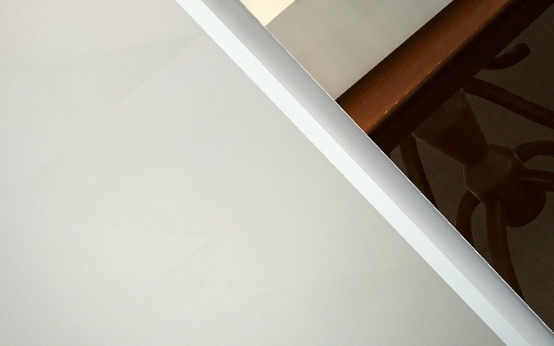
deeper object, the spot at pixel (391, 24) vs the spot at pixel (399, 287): the spot at pixel (391, 24)
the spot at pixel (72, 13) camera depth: 202 centimeters
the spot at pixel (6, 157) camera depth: 208 centimeters
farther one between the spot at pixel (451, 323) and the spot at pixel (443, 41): the spot at pixel (443, 41)
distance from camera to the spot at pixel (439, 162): 510 centimeters
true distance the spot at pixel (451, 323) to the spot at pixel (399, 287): 7 centimeters
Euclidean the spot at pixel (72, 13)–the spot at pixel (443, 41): 173 centimeters
